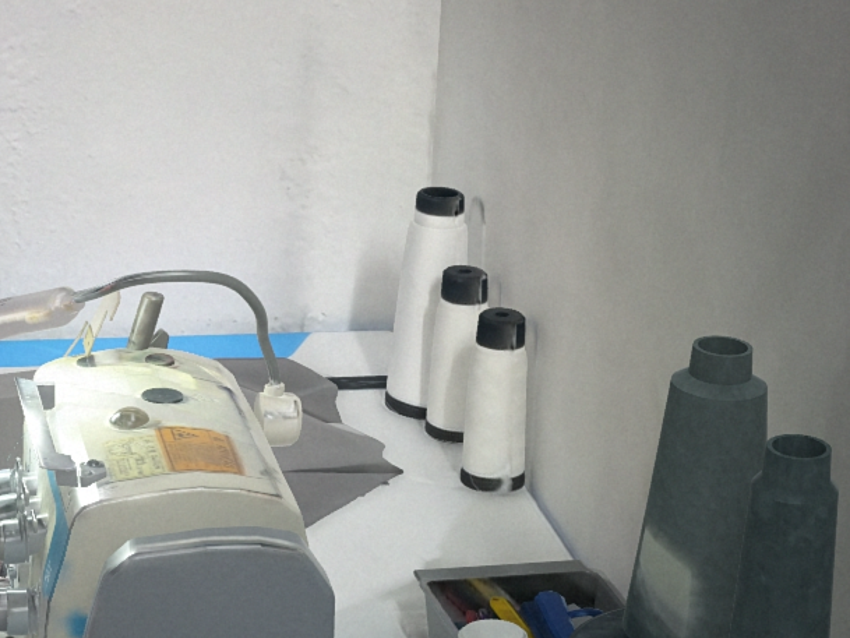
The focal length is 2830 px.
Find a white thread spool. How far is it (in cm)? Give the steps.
Location: (501, 439)
Opposite edges: (491, 492), (496, 307)
Span in pixels = √((496 - 491)² + (492 - 307)²) = 185 px
Actual span ≈ 13.6 cm
Distance from the camera = focal length · actual span / span in pixels = 2830 · 13.6 / 185 = 208.0 cm
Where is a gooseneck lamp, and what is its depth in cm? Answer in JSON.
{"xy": [41, 305], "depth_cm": 156.4}
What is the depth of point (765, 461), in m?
1.331
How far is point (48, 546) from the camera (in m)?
1.507
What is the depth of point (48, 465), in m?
1.472
